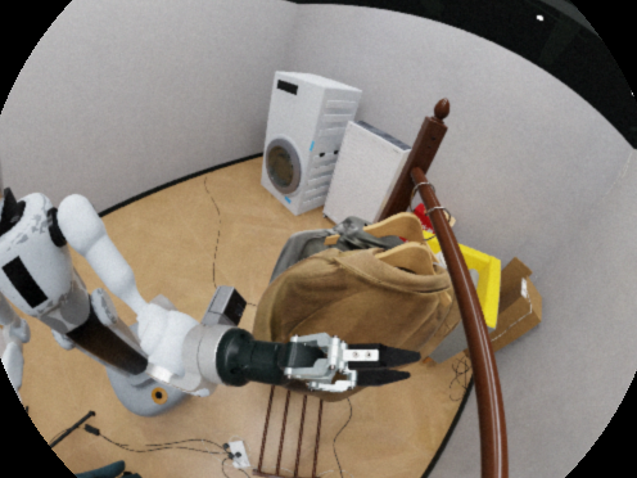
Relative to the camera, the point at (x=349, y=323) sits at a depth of 48.9 cm.
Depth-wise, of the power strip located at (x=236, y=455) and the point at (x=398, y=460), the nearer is the power strip located at (x=236, y=455).
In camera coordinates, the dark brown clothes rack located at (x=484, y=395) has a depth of 13.6 cm.
